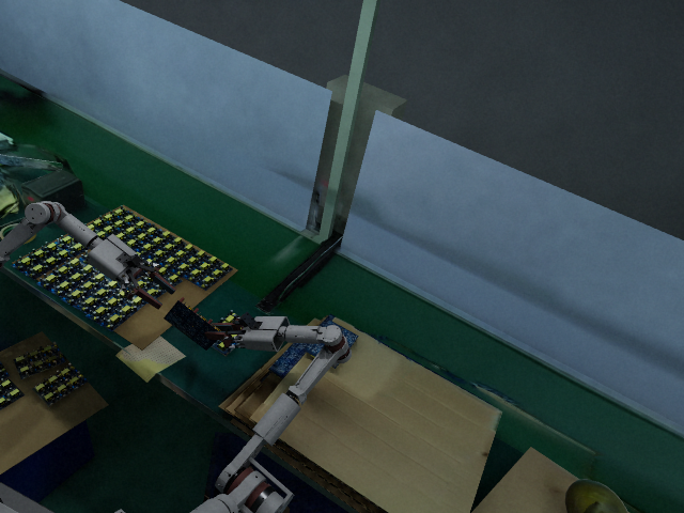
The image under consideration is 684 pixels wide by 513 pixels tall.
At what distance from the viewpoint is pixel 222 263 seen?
158.6 cm

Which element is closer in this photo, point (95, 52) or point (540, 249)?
point (540, 249)

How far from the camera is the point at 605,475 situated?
1.282m

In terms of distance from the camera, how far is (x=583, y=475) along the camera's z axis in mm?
1268

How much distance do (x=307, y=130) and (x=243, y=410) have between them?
3.008 ft

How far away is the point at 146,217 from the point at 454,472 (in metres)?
1.288

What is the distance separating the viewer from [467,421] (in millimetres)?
1204

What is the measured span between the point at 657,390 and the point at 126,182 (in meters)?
1.934

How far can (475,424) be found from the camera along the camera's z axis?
1201 millimetres

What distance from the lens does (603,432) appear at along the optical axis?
1388 millimetres

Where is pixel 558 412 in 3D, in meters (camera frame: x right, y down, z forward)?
(0.637, 0.458, 1.411)

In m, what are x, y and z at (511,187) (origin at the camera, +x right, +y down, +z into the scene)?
(0.477, -0.194, 1.349)

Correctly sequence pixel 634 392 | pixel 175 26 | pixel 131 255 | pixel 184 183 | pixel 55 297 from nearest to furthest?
pixel 131 255 < pixel 55 297 < pixel 634 392 < pixel 175 26 < pixel 184 183

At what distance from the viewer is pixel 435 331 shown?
155.8 centimetres

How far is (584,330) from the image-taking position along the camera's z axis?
1456 millimetres

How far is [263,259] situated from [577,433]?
1.104 metres

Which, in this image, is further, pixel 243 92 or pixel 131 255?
pixel 243 92

